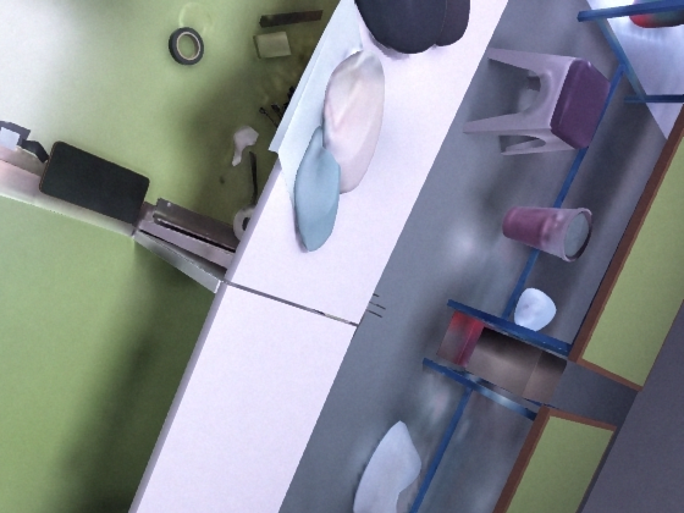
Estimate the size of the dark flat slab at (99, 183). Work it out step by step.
Physical span ≈ 16.3 cm
Edges: (45, 164), (143, 200)
Span in pixels = sqrt((143 - 45)^2 + (200 - 164)^2) = 104 px
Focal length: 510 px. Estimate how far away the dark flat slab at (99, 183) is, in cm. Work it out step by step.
Depth = focal length * physical span / span in pixels = 510 * 16.3 / 104 = 79.9 cm
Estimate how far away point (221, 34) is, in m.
0.899
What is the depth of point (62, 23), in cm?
75.8
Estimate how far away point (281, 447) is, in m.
0.779
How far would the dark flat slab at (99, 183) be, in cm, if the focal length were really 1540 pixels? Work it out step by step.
Depth = focal length * physical span / span in pixels = 1540 * 16.3 / 104 = 241.4 cm
